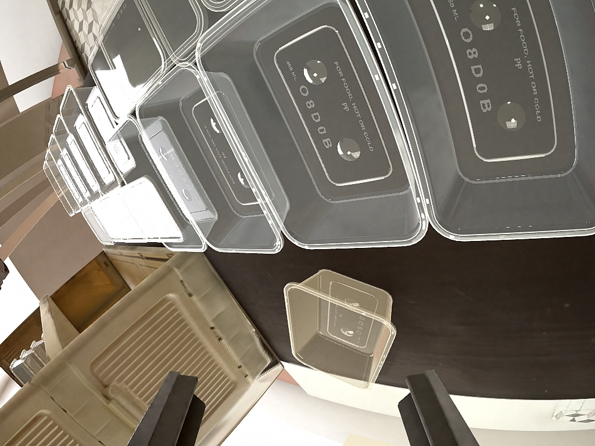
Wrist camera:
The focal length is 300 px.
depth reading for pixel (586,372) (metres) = 0.19
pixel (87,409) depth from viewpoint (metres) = 0.27
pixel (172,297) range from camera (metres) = 0.39
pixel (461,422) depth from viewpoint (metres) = 0.07
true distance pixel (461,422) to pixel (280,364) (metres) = 0.50
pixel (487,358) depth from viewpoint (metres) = 0.26
